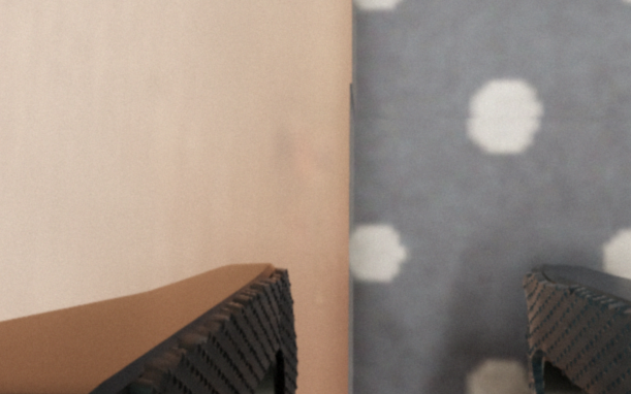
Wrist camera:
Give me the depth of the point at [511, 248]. 14.9 cm
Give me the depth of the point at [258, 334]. 9.6 cm
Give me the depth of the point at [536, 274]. 11.8 cm
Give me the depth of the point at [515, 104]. 14.8 cm
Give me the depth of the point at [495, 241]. 15.0 cm
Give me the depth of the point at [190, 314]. 7.9 cm
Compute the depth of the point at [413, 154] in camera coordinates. 15.2 cm
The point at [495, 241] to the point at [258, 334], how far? 6.1 cm
